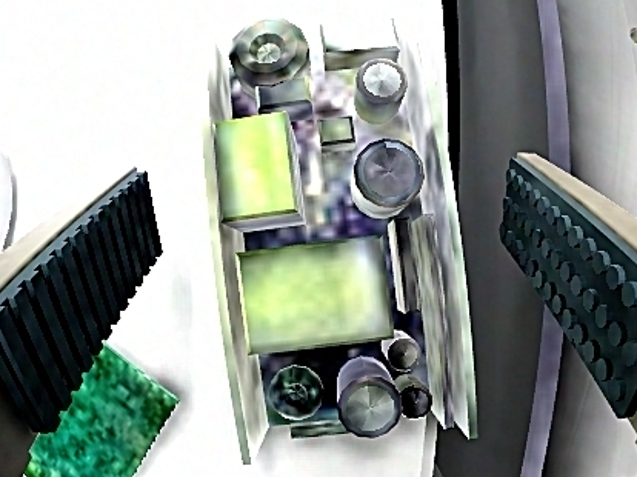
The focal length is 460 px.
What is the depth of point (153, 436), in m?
0.12
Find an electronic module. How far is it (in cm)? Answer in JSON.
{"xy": [326, 165], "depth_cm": 11.4}
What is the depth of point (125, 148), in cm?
12.1
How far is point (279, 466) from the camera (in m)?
0.12
